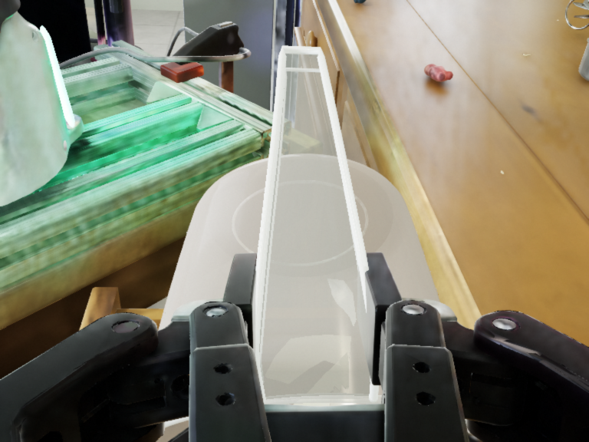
What is the vertical displacement of the red jelly sweet near (440,72) from the gripper axis in the gripper's frame, in inches? Reply in plain English. -> Go 1.6 in up.
Along the approach vector, what's the offset from the TCP to the red jelly sweet near (440,72), in inches? Reply in plain English. -> 11.7 in.
In this picture, the red jelly sweet near (440,72) is left of the gripper or right? Reply in plain English. -> Right, I think.
